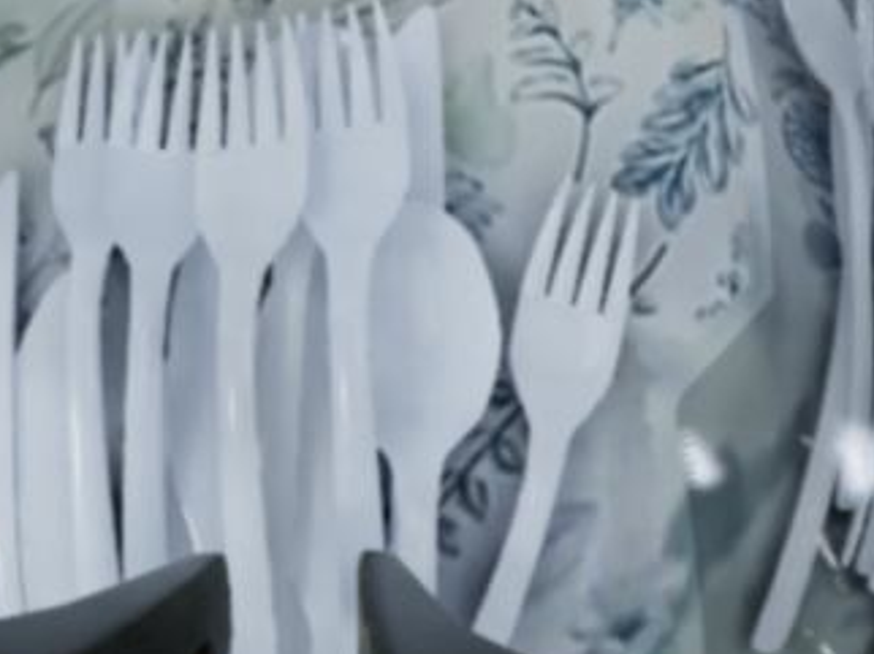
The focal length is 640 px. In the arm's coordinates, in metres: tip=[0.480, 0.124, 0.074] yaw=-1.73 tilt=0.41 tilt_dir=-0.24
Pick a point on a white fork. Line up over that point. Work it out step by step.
White fork: pixel (164, 204)
Spot straight below the gripper: (302, 557)
Gap right in the image ≈ -0.029 m
Gap up in the image ≈ 0.067 m
Image right, in the arm's axes = (cos(yaw), sin(yaw)) = (cos(-1.73), sin(-1.73)) = (-0.159, -0.987)
Image up, in the arm's axes = (-sin(yaw), cos(yaw)) = (0.987, -0.159)
Move = gap right · image right + gap up · image up = -0.029 · (-0.159, -0.987) + 0.067 · (0.987, -0.159) = (0.071, 0.018) m
New position = tip + move = (0.480, 0.124) + (0.071, 0.018) = (0.551, 0.142) m
Distance to move = √(0.071² + 0.018²) = 0.073 m
Lined up before moving (within 0.02 m)? 0.073 ≥ 0.02, so no
